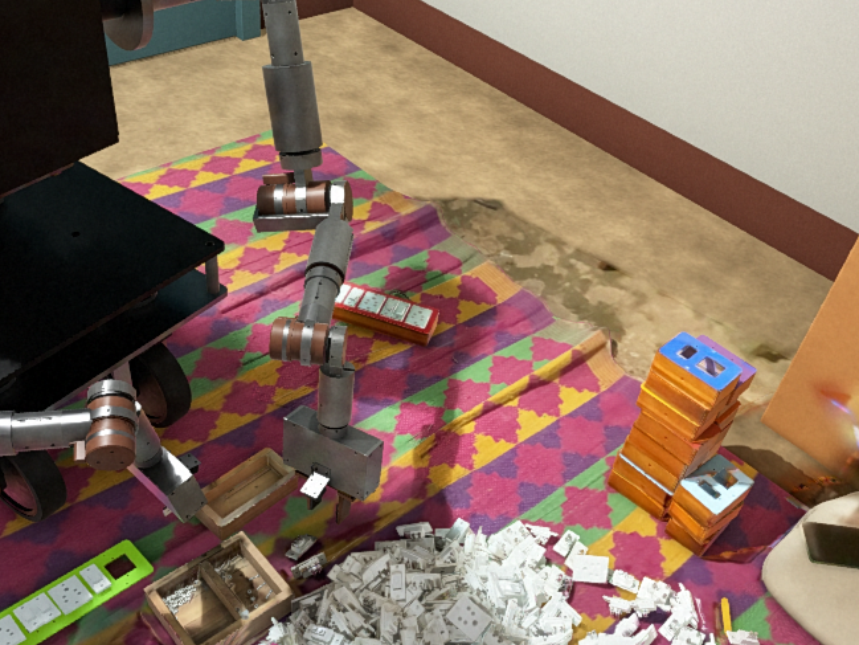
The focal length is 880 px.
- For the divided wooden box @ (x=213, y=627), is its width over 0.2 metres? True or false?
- false
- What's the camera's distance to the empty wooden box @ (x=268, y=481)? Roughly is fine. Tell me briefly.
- From the viewpoint of this photo, the empty wooden box @ (x=268, y=481) is 1.5 metres away.
